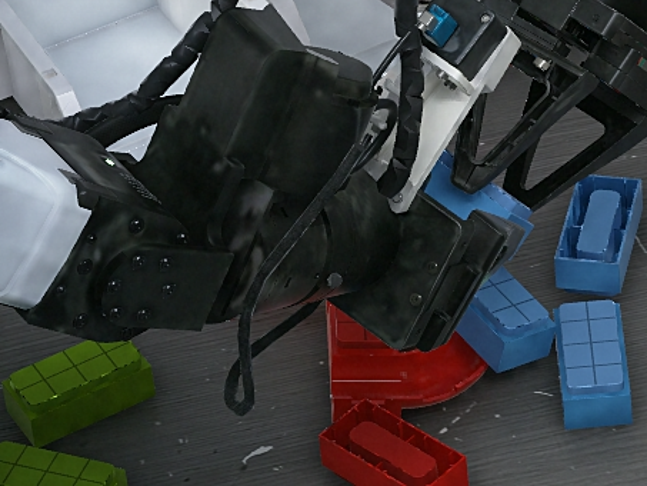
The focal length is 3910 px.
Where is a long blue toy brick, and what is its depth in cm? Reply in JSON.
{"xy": [602, 375], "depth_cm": 181.9}
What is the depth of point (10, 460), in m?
1.797
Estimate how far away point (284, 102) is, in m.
1.536
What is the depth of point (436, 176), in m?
1.731
